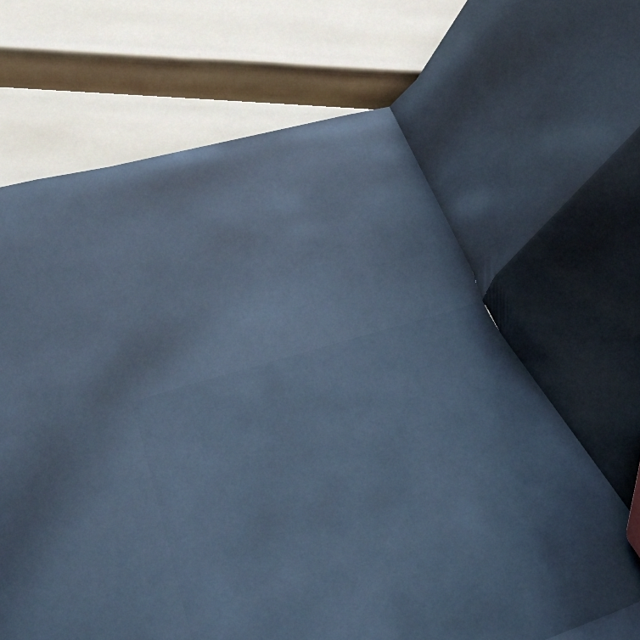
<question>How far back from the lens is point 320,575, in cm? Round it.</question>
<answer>about 8cm</answer>
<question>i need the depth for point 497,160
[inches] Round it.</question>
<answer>about 4in</answer>
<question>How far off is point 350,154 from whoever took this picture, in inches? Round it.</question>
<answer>about 4in</answer>
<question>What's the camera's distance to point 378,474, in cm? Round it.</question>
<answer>about 8cm</answer>
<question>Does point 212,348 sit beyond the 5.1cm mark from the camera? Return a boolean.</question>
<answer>true</answer>
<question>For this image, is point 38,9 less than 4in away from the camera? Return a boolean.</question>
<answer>false</answer>
